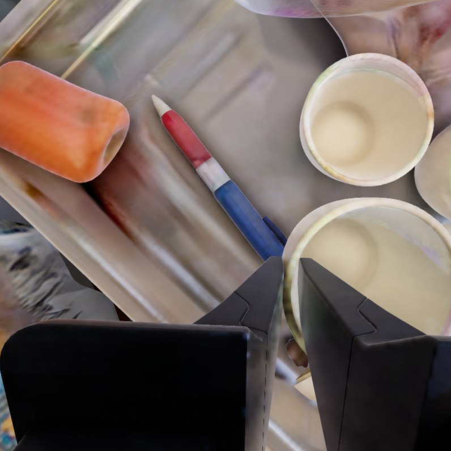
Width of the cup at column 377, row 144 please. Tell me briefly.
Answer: The cup at column 377, row 144: about 5.7cm.
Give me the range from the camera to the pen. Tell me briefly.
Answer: Roughly 17.3cm.
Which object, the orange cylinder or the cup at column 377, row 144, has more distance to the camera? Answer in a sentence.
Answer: The cup is further away.
